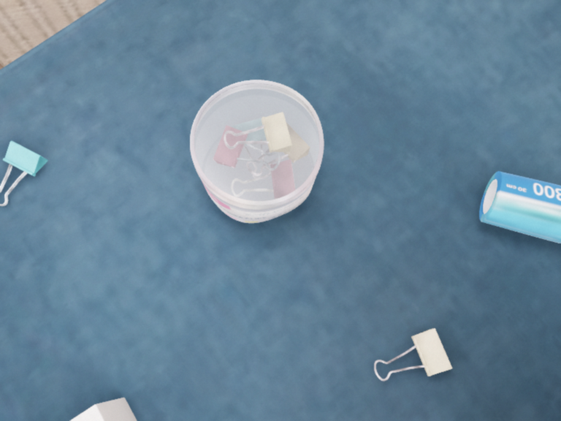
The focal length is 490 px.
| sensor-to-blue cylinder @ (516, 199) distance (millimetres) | 369 |
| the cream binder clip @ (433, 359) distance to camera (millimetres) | 367 |
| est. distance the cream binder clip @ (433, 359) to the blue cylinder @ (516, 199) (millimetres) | 137 |
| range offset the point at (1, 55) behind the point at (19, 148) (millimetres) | 532 |
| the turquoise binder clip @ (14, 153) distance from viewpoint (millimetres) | 419 |
